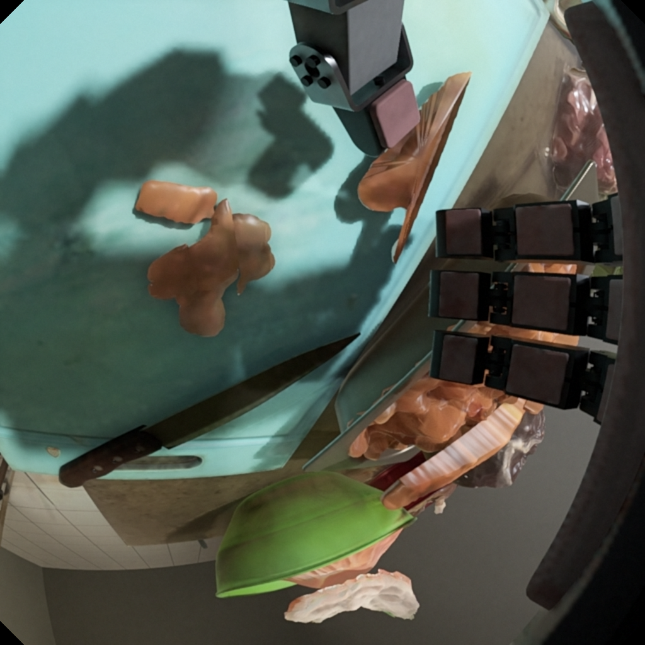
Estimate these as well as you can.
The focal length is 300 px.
Estimate depth: the green plastic bowl seen at column 327, row 530. I need it in centimeters. Roughly is fine. ~28 centimetres
Please tell me the depth of the brown handled knife seen at column 265, row 390 as seen from the camera. I need it in centimeters. Roughly is fine. ~21 centimetres
What's the length of the vector from the raw meat slice seen at column 380, row 183 to the green plastic bowl seen at column 327, row 530, in centimeters? Roughly is fine. ~33 centimetres
Q: distance between pixel column 171, row 109 and the brown handled knife seen at column 265, row 390, in centimeters? Roughly is fine. ~18 centimetres
distance from camera to pixel column 406, row 324, in centimeters? Roughly is fine. ~23 centimetres
Is the raw meat slice seen at column 380, row 183 further back in the scene than pixel column 188, row 445? No
